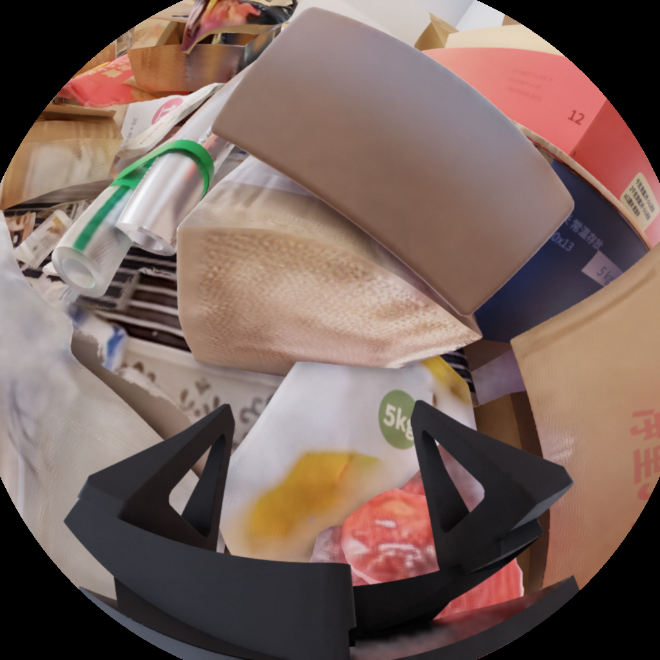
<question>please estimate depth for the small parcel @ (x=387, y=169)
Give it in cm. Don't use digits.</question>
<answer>seven centimetres</answer>
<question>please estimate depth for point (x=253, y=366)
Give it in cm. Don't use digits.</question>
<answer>eighteen centimetres</answer>
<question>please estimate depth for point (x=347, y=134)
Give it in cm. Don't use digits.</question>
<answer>six centimetres</answer>
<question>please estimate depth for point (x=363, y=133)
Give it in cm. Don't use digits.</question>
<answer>six centimetres</answer>
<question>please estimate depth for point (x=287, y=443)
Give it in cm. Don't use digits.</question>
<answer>fourteen centimetres</answer>
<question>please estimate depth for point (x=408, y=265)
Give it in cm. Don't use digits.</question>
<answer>nine centimetres</answer>
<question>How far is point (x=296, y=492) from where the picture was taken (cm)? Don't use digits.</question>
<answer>fourteen centimetres</answer>
